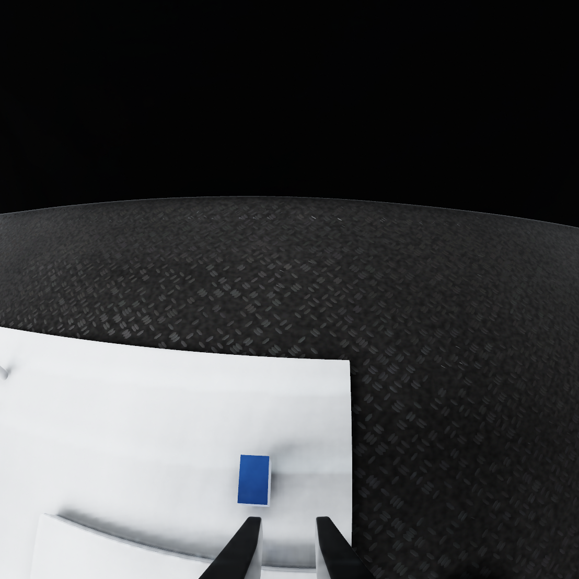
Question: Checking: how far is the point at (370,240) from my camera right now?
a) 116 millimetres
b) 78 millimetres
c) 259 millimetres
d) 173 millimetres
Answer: c

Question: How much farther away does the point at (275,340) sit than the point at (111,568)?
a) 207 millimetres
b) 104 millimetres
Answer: b

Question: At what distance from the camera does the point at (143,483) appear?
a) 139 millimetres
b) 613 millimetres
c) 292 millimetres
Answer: a

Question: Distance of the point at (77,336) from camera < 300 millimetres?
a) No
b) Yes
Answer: b

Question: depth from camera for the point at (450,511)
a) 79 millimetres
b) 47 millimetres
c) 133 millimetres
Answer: c

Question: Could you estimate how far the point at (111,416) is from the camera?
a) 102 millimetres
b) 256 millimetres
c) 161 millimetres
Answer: c

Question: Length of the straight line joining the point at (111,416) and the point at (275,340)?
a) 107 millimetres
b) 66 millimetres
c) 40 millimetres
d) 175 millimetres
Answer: a

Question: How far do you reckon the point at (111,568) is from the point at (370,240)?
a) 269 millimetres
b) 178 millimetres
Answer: a

